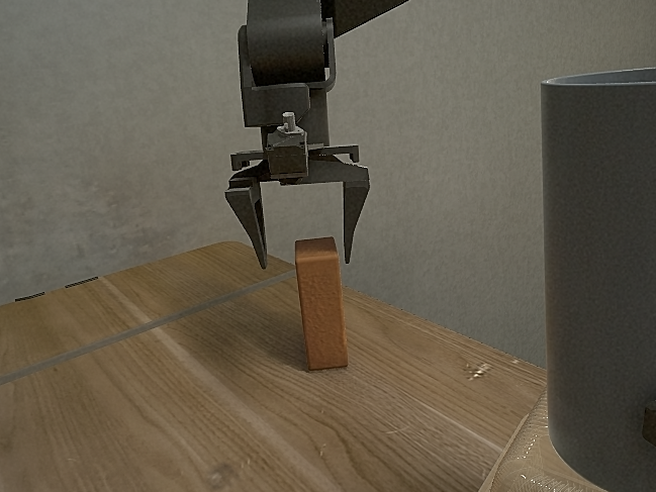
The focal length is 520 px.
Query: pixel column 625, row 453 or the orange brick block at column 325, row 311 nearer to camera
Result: pixel column 625, row 453
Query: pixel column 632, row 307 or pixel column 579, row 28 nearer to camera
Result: pixel column 632, row 307
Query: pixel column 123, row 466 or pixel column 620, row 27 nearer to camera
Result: pixel column 123, row 466
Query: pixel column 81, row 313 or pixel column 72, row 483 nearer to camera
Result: pixel column 72, row 483
